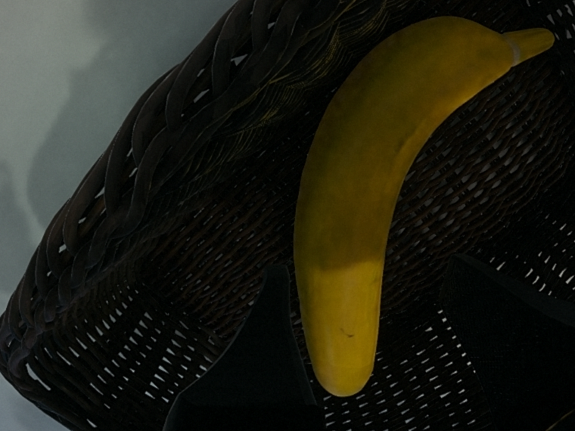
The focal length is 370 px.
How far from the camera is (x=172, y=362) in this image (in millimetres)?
176

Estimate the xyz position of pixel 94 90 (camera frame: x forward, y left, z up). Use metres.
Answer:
(0.158, 0.097, 0.063)

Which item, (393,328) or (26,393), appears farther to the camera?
(393,328)

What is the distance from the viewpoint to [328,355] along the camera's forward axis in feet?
0.490

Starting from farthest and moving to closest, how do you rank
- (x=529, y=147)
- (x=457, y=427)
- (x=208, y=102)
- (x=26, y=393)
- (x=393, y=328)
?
(x=393, y=328), (x=529, y=147), (x=457, y=427), (x=26, y=393), (x=208, y=102)

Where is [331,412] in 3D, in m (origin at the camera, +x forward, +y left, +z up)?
(0.193, -0.028, -0.116)

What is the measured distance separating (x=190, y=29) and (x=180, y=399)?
0.494 feet

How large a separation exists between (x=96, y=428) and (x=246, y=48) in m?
0.165

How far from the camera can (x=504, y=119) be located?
14.4cm

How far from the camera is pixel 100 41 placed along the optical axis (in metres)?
0.147

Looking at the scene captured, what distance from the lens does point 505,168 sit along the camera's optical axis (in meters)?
0.153

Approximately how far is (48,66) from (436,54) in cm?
18.3

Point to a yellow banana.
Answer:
(341, 212)

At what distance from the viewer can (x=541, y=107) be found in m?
0.142

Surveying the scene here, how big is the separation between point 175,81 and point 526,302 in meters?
0.102

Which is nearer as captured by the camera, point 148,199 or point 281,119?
point 148,199

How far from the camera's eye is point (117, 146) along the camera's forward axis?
0.065 meters

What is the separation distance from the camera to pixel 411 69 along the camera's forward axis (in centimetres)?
10.5
